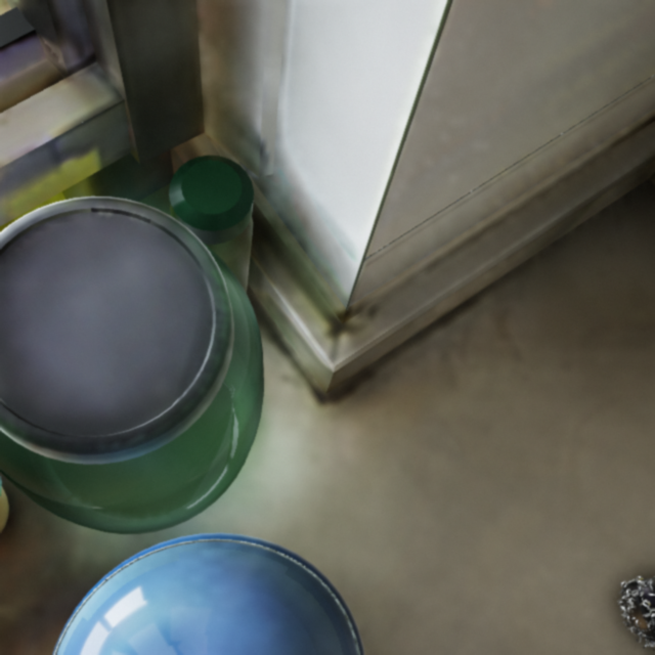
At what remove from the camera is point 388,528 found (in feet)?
1.60

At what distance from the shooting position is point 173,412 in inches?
12.76

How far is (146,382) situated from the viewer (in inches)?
12.90

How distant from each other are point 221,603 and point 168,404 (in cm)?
7.0

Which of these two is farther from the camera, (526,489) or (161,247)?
(526,489)

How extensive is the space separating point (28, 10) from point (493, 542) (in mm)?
315

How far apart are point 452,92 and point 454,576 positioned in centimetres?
26.6

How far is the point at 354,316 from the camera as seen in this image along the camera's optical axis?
1.533 feet

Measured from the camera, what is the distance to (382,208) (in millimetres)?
353

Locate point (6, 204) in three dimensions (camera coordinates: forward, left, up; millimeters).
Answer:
(409, 130, 50)

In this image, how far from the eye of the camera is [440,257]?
47.8 cm

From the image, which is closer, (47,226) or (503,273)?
(47,226)

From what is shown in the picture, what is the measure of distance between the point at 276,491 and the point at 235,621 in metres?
0.15

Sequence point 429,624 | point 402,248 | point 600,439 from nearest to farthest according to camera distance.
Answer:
point 402,248
point 429,624
point 600,439

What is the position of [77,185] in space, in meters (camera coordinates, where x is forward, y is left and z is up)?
(0.470, 0.117, 0.066)

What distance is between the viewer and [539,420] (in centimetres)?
50.9

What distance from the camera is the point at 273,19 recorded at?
0.33m
